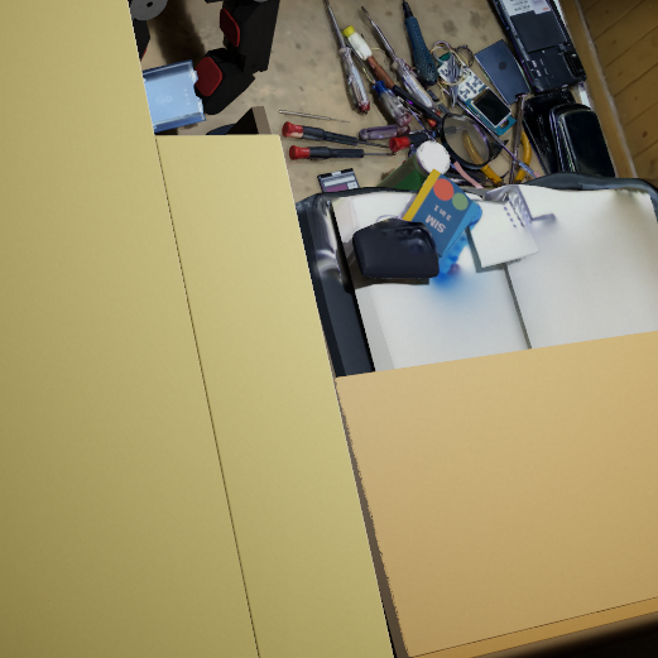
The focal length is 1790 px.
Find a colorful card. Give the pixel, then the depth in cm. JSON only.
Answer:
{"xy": [448, 203], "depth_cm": 161.3}

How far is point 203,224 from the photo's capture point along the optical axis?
3.950ft

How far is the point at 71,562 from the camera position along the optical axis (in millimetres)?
1085

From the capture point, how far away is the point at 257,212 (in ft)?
4.022

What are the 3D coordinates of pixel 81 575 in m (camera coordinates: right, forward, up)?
(-0.150, 1.086, -0.149)

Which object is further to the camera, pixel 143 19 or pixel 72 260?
pixel 143 19

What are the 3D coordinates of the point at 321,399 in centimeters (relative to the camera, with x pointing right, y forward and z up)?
(-0.5, 120.1, -4.7)

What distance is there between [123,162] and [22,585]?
0.294 meters

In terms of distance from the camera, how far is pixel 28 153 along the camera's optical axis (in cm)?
116.2

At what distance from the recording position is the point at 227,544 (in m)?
1.136

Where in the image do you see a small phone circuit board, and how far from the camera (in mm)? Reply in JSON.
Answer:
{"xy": [475, 97], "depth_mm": 1911}

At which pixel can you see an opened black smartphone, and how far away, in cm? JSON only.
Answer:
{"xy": [567, 62], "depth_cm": 196.3}

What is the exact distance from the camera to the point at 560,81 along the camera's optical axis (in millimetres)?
1954

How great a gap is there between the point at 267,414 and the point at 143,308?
10.7 centimetres

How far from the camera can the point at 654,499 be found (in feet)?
4.429

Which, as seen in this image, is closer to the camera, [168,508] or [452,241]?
[168,508]

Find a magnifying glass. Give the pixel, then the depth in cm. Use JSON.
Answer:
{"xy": [470, 147], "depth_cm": 187.2}

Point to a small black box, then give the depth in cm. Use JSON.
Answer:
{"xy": [394, 254], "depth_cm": 156.1}

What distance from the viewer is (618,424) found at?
135.7cm

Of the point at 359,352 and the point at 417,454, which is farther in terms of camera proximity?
the point at 359,352

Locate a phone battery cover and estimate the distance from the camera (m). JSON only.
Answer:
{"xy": [510, 80], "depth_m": 1.951}

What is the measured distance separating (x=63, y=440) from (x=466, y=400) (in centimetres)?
32.7

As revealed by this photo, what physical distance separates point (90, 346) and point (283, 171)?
0.663 ft
